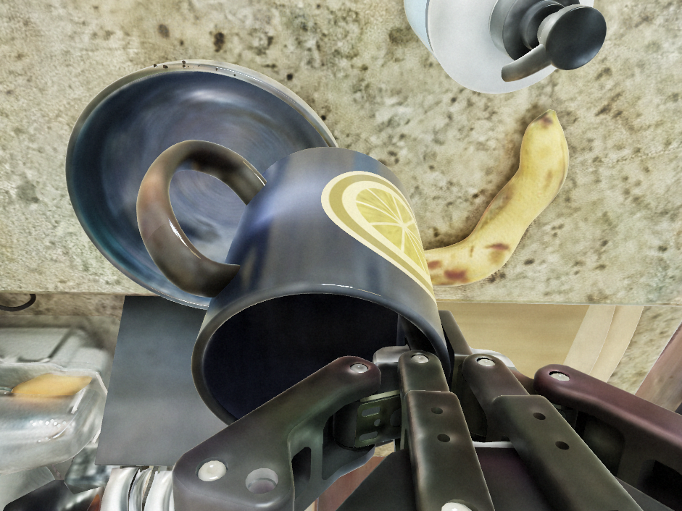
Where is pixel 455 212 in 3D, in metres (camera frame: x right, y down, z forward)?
(0.096, -0.036, 0.373)

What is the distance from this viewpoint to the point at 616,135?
33.5 cm

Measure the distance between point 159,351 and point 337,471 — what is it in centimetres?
38.8

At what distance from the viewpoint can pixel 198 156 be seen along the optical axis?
0.557 feet

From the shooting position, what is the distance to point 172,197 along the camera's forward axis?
0.35 metres

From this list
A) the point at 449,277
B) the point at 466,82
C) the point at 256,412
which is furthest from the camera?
the point at 449,277

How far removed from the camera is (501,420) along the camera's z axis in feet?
0.33

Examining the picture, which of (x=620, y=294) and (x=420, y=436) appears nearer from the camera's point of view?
(x=420, y=436)

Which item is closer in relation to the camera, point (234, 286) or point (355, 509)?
point (355, 509)

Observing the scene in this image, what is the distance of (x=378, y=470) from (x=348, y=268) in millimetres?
55

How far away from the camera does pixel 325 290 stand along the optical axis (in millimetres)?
118

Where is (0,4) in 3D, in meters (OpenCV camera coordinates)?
(-0.221, -0.163, 0.285)

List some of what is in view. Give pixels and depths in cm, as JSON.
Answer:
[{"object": "knife", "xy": [117, 500], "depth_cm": 41.1}, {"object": "dark navy mug", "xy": [289, 306], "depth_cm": 22.1}]

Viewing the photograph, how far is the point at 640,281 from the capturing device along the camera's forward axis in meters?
0.42

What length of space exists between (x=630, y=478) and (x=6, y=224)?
461 mm

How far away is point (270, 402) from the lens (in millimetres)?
102

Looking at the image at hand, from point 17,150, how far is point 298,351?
300mm

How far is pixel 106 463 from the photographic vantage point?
41.4 centimetres
